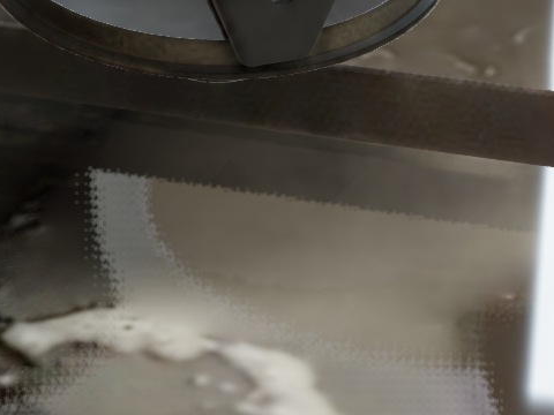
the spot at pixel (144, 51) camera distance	44.9 cm
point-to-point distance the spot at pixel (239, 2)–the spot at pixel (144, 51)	2.6 cm
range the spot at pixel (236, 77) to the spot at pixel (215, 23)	2.7 cm
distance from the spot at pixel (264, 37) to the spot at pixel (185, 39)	1.7 cm
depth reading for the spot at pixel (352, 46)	45.5 cm
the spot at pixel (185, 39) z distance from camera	44.6 cm
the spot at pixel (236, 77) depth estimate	44.7 cm
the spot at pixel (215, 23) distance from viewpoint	47.0 cm
